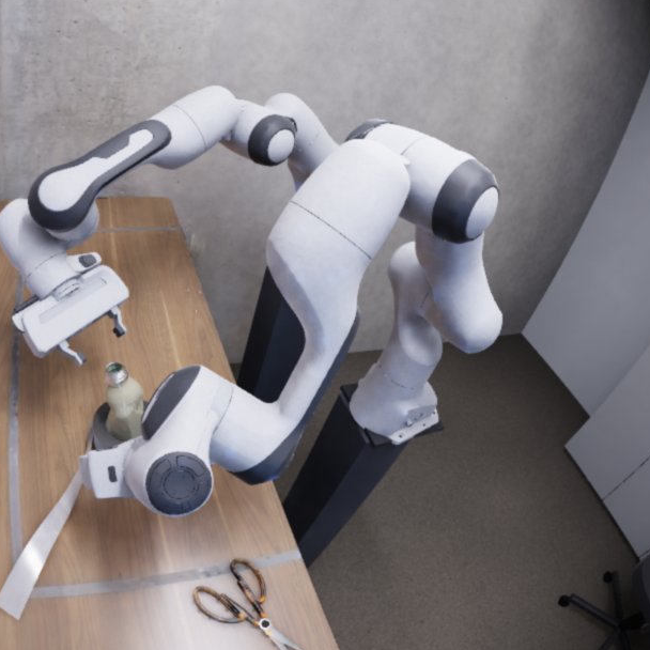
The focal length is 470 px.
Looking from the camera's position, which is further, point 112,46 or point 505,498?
point 505,498

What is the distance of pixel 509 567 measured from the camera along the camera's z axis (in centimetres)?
178.6

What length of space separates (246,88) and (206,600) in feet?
4.71

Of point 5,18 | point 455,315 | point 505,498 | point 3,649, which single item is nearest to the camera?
point 3,649

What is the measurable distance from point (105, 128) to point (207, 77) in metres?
0.37

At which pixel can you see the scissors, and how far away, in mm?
(244,616), 613 mm

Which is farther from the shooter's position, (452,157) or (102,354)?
(102,354)

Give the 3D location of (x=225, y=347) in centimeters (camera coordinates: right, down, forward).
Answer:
(-46.3, 10.8, 214.7)

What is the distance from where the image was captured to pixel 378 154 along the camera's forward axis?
18.06 inches

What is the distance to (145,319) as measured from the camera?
105.2 cm

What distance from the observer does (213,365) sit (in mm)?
1010

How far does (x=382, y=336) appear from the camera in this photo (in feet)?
8.49

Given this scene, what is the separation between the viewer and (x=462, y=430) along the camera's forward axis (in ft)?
7.73

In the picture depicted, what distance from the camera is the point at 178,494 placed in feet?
1.44

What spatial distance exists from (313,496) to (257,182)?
3.617ft

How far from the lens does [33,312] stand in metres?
0.62

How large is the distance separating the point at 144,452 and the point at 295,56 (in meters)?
1.39

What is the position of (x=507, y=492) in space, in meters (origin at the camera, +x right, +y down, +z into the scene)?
(0.917, 0.812, 2.115)
